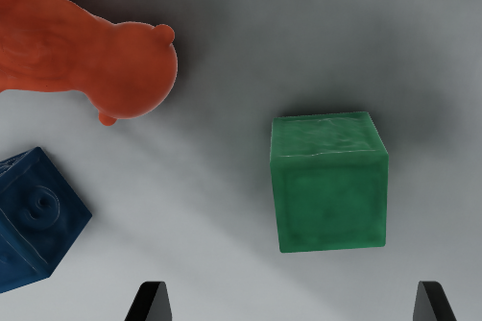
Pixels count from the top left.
Is the orange toy at <120, 78> less than 7 cm away from the gripper tips or not? Answer: No
pointing line of jaws within 5 cm of the green block at <329, 185> Answer: Yes
By how much should the gripper move forward to bring its tips level with the navy blue block at <18, 194>? Answer: 6.6 cm
Camera view: the navy blue block at <18, 194> left or right of the gripper? Answer: Left
In the left-right direction, how far is the spot at <51, 36> from the fingers? Answer: 10.1 cm left
Where is the spot at <51, 36> vertically relative to where my hand is pointing, in the wrist camera image? Answer: 7.6 cm up
